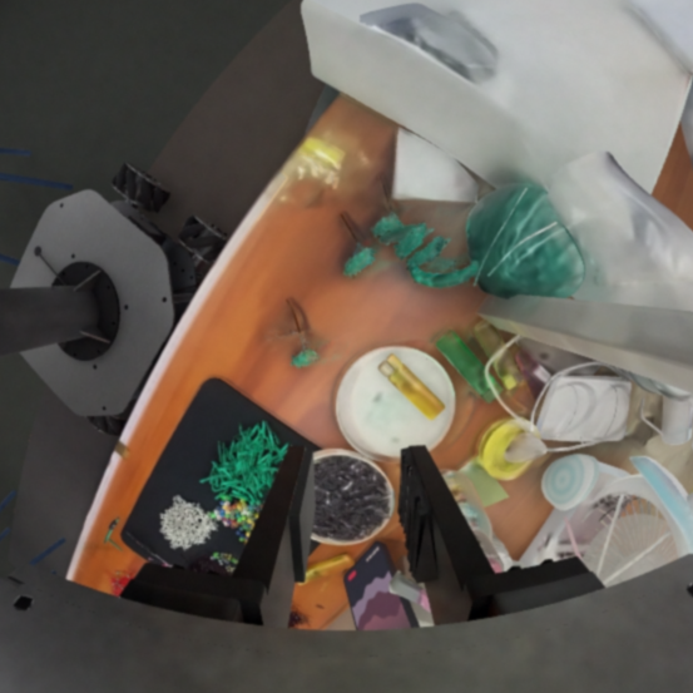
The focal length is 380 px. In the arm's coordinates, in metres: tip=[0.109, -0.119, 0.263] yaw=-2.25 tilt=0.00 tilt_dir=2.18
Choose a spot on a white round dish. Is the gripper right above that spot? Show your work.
White round dish: pixel (360, 405)
Where the gripper would land: (352, 363)
Gap right in the picture ≈ 0.009 m
Gap up in the picture ≈ -0.042 m
Picture right, in the arm's axes = (cos(yaw), sin(yaw)) = (cos(-2.25), sin(-2.25)) = (-0.628, -0.778)
Picture up, in the arm's axes = (-sin(yaw), cos(yaw)) = (0.778, -0.628)
Move = gap right × picture right + gap up × picture up = 0.009 × (-0.628, -0.778) + (-0.042) × (0.778, -0.628) = (-0.038, 0.019) m
Target = tip + move = (0.109, -0.119) + (-0.038, 0.019) = (0.071, -0.100) m
Distance to move = √((-0.038)² + 0.019²) = 0.042 m
Lined up (within 0.02 m)? 0.042 ≥ 0.02, so no
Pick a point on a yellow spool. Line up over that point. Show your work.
Yellow spool: pixel (516, 454)
Where the gripper would land: (352, 363)
Gap right in the picture ≈ 0.173 m
Gap up in the picture ≈ -0.094 m
Picture right, in the arm's axes = (cos(yaw), sin(yaw)) = (cos(-2.25), sin(-2.25)) = (-0.628, -0.778)
Picture up, in the arm's axes = (-sin(yaw), cos(yaw)) = (0.778, -0.628)
Move = gap right × picture right + gap up × picture up = 0.173 × (-0.628, -0.778) + (-0.094) × (0.778, -0.628) = (-0.182, -0.076) m
Target = tip + move = (0.109, -0.119) + (-0.182, -0.076) = (-0.073, -0.195) m
Distance to move = √((-0.182)² + (-0.076)²) = 0.197 m
Lined up to begin with (within 0.02 m)? 0.197 ≥ 0.02, so no
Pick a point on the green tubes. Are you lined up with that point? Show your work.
Green tubes: pixel (270, 445)
Where the gripper would land: (352, 363)
Gap right in the picture ≈ -0.082 m
Gap up in the picture ≈ -0.086 m
Picture right, in the arm's axes = (cos(yaw), sin(yaw)) = (cos(-2.25), sin(-2.25)) = (-0.628, -0.778)
Picture up, in the arm's axes = (-sin(yaw), cos(yaw)) = (0.778, -0.628)
Move = gap right × picture right + gap up × picture up = -0.082 × (-0.628, -0.778) + (-0.086) × (0.778, -0.628) = (-0.015, 0.118) m
Target = tip + move = (0.109, -0.119) + (-0.015, 0.118) = (0.094, -0.001) m
Distance to move = √((-0.015)² + 0.118²) = 0.119 m
Lined up (within 0.02 m)? 0.119 ≥ 0.02, so no
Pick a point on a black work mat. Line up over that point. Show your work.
Black work mat: pixel (224, 407)
Where the gripper would land: (352, 363)
Gap right in the picture ≈ -0.129 m
Gap up in the picture ≈ -0.049 m
Picture right, in the arm's axes = (cos(yaw), sin(yaw)) = (cos(-2.25), sin(-2.25)) = (-0.628, -0.778)
Picture up, in the arm's axes = (-sin(yaw), cos(yaw)) = (0.778, -0.628)
Move = gap right × picture right + gap up × picture up = -0.129 × (-0.628, -0.778) + (-0.049) × (0.778, -0.628) = (0.043, 0.131) m
Target = tip + move = (0.109, -0.119) + (0.043, 0.131) = (0.152, 0.012) m
Distance to move = √(0.043² + 0.131²) = 0.138 m
Lined up to begin with (within 0.02 m)? 0.138 ≥ 0.02, so no
